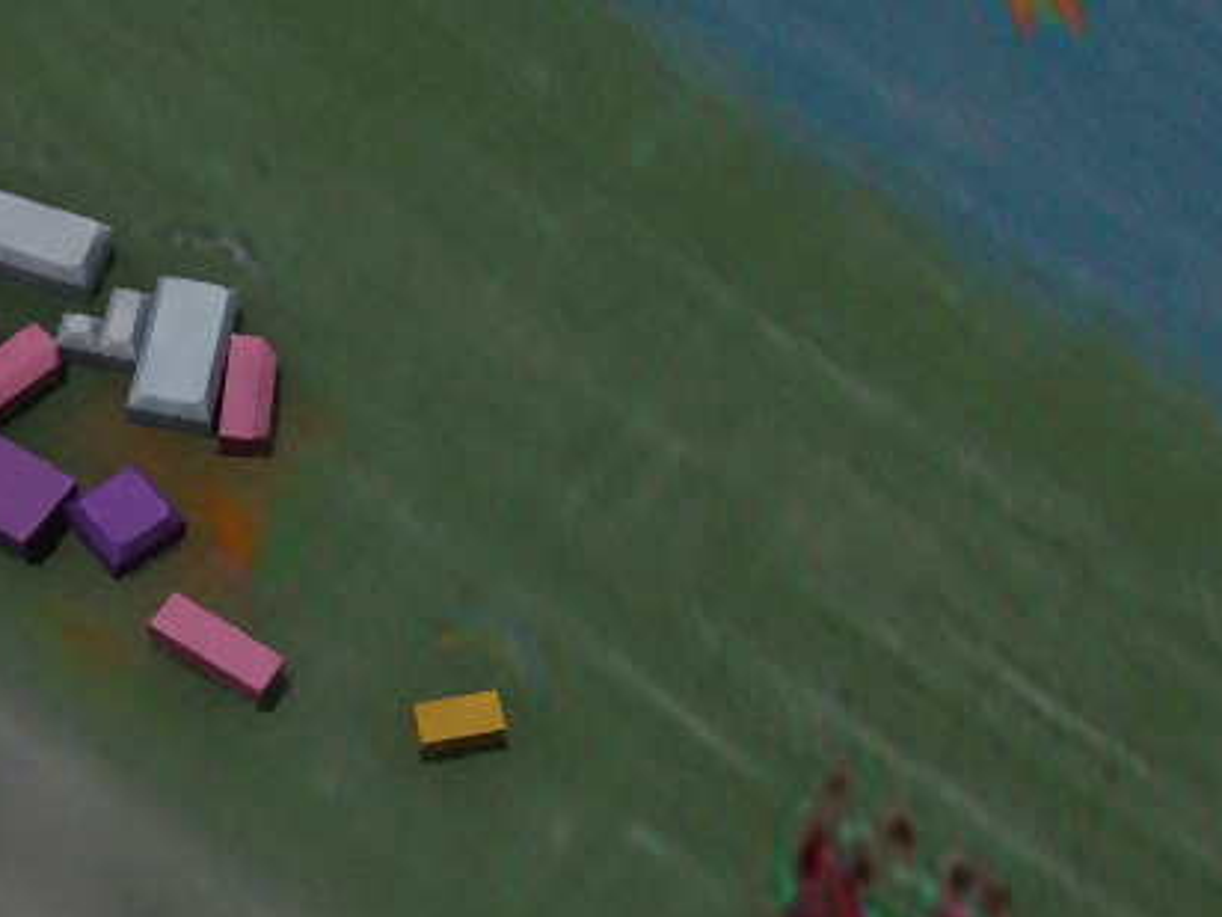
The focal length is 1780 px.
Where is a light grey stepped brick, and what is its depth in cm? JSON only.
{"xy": [99, 339], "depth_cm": 17.9}
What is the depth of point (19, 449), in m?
0.17
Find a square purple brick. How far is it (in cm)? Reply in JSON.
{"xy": [117, 541], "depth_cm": 16.7}
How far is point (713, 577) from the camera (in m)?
0.19
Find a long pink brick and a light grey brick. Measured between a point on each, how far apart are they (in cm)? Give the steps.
Long pink brick: at (7, 363), depth ≈ 17.4 cm
Light grey brick: at (191, 366), depth ≈ 17.8 cm
Offset in the image plane ≈ 1.7 cm
Depth offset = 17.8 - 17.4 = 0.4 cm
Total distance = sqrt(offset in the image plane^2 + depth offset^2) = sqrt(1.7^2 + 0.4^2) = 1.7 cm
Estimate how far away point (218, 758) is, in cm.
16.4
